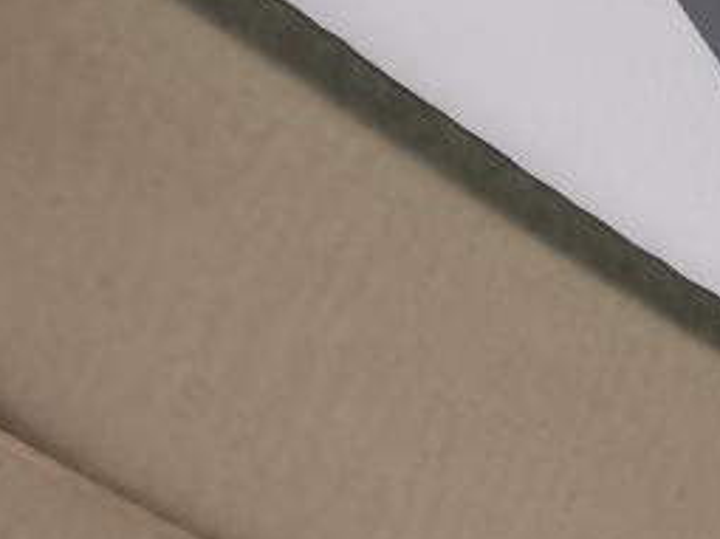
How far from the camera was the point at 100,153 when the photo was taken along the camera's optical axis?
9.88 inches

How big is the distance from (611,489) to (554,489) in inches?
0.56

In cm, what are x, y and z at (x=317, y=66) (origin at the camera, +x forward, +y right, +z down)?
(27.4, -0.7, -3.2)

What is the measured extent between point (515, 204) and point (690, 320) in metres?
0.05

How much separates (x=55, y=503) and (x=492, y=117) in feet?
0.35

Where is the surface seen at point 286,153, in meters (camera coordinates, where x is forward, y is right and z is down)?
(0.271, -0.011, -0.018)

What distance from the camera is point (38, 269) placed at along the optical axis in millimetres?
246

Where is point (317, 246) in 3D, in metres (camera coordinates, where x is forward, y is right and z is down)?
(0.275, -0.007, -0.004)

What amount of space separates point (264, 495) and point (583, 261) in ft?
0.25

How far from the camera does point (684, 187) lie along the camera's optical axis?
333mm

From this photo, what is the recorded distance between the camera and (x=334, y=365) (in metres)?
0.28

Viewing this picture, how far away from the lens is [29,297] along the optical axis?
9.65 inches

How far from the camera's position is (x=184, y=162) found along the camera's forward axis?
0.26 m

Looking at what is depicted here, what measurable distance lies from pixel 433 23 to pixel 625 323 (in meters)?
0.07

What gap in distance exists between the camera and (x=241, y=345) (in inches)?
10.52

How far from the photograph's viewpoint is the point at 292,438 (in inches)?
10.77

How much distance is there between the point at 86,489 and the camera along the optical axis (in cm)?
24.6
